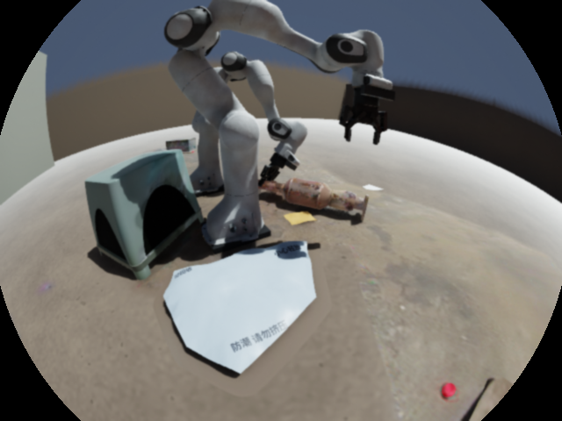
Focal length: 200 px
What distance is the rusty brown pipe at (290, 190) from the camera at, in cm?
83.1 centimetres

How far into the scene is the white flat panel at (225, 303), counting from the camera, in cm?
39.3 centimetres

What is the true 3D distance from the green plastic stool at (158, 191) to the rusty brown pipe at (290, 190), in cm?
51.0 centimetres

Going by depth from the camera, is the green plastic stool at (158, 191) the nearer one relative to pixel (185, 201)? Return a boolean.
true

I want to know how far pixel (240, 228) is from the camera. [cm]
62.8 centimetres

I want to know how far pixel (372, 186) is from the camera. [cm]
113.2 centimetres

Find the distance between pixel (375, 109) and the camera. [cm]
47.3 centimetres

Find the depth of pixel (202, 67). [cm]
39.6 centimetres

